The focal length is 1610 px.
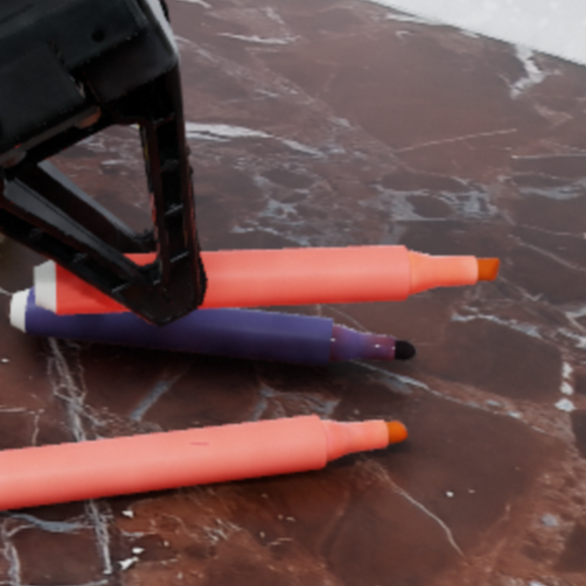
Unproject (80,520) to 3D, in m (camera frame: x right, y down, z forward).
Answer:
(-0.055, 0.059, 0.416)

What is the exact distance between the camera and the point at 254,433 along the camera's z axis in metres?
0.43

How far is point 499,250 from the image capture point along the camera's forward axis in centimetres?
57.0

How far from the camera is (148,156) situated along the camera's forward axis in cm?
37.8

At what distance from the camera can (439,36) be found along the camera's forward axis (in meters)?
0.76

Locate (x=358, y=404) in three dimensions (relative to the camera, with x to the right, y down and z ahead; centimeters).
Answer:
(1.9, 3.3, 47.6)

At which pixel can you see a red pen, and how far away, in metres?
[260, 267], 0.419 metres

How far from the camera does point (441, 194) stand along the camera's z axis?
0.61m

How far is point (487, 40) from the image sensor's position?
0.76 meters

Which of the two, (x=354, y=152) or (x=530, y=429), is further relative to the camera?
(x=354, y=152)

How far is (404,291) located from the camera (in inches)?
16.82

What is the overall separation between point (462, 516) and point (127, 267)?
0.369ft

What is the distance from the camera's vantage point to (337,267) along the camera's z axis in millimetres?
422

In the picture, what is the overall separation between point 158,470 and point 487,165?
0.844 ft

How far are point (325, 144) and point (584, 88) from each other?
0.14 meters

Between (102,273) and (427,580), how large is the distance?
11.2 cm

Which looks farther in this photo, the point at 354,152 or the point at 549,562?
the point at 354,152

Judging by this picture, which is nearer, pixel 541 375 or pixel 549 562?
pixel 549 562
